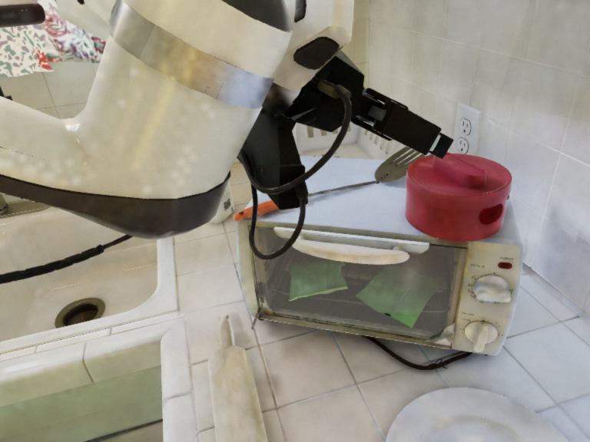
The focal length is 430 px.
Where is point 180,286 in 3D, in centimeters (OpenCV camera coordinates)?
(-21.0, 12.0, 79.3)

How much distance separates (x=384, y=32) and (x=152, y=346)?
90.0 cm

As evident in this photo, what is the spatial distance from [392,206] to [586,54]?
1.052ft

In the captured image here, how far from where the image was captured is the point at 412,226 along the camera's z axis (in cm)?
53.9

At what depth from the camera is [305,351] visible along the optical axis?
64.3 cm

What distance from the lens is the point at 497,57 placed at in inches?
28.56

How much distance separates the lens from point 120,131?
0.768ft

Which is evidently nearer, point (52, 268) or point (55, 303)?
point (52, 268)

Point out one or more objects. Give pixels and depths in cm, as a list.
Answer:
- red container [460,212]: 48.6 cm
- orange handled slotted spatula [382,175]: 65.0 cm
- dark cord [465,354]: 60.5 cm
- wooden rolling pin [236,421]: 49.1 cm

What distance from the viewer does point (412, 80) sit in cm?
100.4

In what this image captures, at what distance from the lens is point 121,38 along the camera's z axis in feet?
0.731

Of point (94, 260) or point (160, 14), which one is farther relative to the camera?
point (94, 260)

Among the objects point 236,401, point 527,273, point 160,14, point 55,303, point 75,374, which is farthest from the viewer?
point 55,303

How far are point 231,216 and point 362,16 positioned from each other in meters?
0.635

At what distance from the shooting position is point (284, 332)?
2.222 ft

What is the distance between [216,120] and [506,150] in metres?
0.658

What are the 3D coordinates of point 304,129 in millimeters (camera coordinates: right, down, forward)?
(27, -257, 1212)

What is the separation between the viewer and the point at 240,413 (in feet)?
1.637
